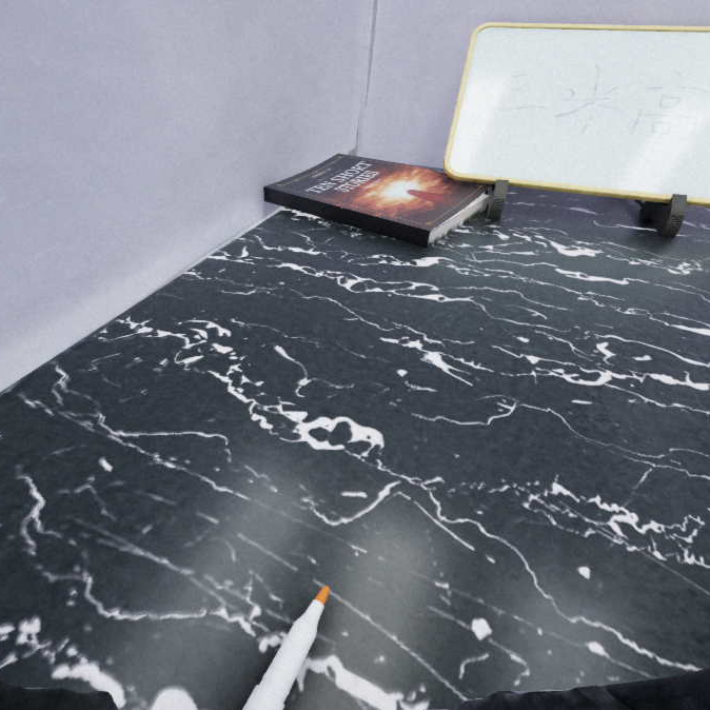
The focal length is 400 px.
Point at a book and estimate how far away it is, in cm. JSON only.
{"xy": [321, 186], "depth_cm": 44.7}
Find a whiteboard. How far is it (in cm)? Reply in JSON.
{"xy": [674, 91], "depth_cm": 41.4}
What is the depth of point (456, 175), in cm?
42.6
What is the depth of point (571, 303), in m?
0.294
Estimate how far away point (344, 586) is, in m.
0.145
